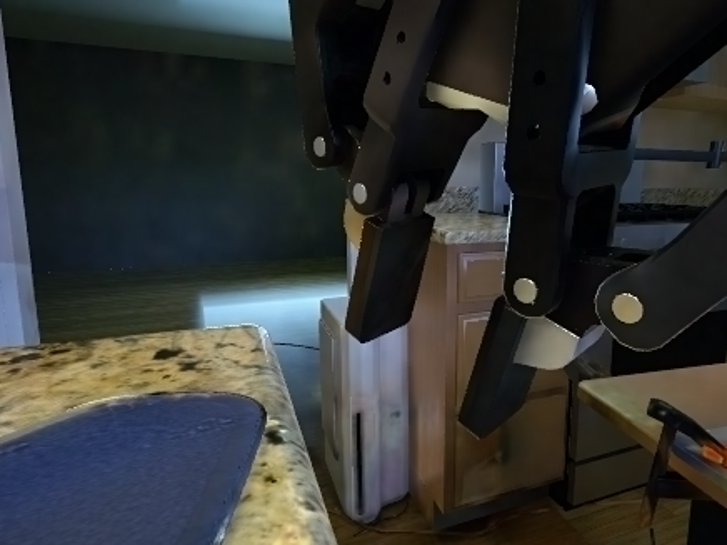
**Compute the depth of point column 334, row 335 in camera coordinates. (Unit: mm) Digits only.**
1530

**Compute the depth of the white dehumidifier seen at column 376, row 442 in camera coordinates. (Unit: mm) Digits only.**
1481

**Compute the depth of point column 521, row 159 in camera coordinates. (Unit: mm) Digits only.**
81

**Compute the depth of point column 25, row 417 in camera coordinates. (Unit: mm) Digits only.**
289

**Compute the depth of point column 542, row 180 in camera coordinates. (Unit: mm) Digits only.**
80

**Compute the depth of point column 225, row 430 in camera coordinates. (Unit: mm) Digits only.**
253

